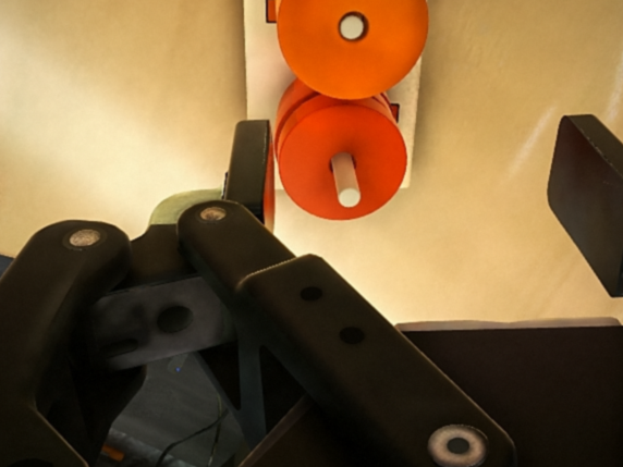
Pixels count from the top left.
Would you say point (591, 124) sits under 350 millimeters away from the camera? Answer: yes
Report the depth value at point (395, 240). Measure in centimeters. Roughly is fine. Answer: That's 27 centimeters.
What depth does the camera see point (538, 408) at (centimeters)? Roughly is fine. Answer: Somewhere near 8 centimeters.
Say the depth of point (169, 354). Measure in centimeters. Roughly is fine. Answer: Depth: 11 centimeters.
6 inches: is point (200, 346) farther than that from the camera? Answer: no
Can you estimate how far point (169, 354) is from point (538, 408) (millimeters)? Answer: 59 millimeters or so.
